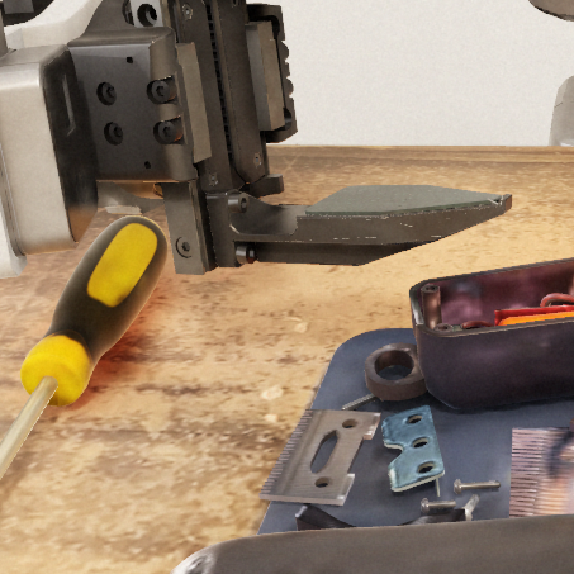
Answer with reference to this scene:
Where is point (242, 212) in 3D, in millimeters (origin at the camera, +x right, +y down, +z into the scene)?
(-11, -19, 344)

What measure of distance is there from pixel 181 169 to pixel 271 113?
4.5 cm

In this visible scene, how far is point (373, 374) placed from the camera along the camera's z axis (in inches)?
14.62

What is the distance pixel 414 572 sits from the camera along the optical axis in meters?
0.286

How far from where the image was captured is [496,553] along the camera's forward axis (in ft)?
0.935

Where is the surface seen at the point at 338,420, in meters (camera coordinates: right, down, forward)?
(0.015, 0.038, 0.373)

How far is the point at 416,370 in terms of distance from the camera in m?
0.370

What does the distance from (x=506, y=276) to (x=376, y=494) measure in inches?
3.16

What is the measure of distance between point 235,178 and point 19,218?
0.083 m

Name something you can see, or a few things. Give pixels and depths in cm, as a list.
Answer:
- blue bracket plate (395,426): 36.2 cm
- grey cutter blade (289,466): 35.5 cm

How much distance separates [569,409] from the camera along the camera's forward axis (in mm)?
368

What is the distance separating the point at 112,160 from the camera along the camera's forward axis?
0.335 metres

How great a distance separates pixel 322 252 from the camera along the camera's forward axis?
341mm

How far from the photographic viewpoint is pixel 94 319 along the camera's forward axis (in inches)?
16.22
